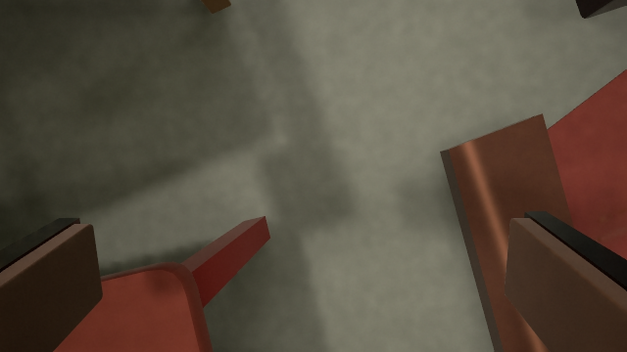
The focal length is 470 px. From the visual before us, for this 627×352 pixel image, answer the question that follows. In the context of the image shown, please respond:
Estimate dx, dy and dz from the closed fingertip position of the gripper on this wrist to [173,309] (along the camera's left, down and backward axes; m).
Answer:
(0.116, 0.098, -0.308)

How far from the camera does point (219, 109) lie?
0.826 m

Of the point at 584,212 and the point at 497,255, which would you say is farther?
the point at 584,212

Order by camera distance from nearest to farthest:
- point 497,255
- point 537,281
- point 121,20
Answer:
point 537,281, point 497,255, point 121,20

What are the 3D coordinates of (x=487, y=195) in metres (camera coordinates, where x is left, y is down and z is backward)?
(-0.272, 0.030, -0.728)

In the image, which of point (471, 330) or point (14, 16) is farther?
point (14, 16)

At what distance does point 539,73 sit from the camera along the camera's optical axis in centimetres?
79.0

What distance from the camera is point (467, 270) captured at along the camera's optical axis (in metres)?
0.799

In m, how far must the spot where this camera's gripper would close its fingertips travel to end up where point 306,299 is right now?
0.760

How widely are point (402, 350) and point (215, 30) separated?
65.1cm

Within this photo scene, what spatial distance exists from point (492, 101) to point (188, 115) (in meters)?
0.530

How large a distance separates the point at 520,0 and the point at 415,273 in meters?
0.500

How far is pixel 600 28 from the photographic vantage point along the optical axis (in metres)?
0.784

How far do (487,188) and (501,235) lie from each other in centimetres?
7.6

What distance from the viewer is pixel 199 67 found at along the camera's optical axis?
0.828m

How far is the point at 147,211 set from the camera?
32.87 inches

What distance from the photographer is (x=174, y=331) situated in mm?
393

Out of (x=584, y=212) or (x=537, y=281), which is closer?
(x=537, y=281)

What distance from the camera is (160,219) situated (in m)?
0.833

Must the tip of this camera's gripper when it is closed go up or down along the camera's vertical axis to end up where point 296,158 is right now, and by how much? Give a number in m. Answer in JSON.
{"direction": "up", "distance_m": 0.045}

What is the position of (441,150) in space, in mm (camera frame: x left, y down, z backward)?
(-220, -45, -801)

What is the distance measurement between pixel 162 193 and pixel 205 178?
83mm

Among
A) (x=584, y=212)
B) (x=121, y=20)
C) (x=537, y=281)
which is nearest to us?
(x=537, y=281)

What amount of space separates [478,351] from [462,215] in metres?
0.245

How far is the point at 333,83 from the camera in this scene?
81.3 centimetres

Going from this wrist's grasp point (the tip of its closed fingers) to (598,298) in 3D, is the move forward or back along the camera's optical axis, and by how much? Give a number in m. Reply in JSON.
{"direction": "back", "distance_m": 0.029}

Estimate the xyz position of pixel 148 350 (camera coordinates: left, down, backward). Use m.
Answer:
(0.140, 0.148, -0.394)
